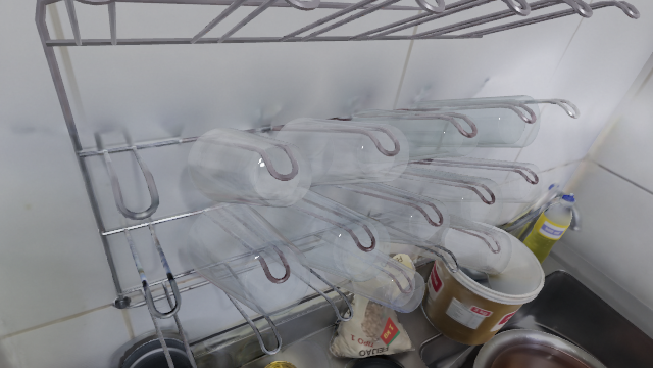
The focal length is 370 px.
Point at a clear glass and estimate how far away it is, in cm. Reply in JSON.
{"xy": [347, 149], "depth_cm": 25.7}
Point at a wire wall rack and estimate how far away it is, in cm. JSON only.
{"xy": [299, 4], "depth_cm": 15.5}
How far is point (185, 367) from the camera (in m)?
0.488
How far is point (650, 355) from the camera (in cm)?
79.4
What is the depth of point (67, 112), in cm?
28.6
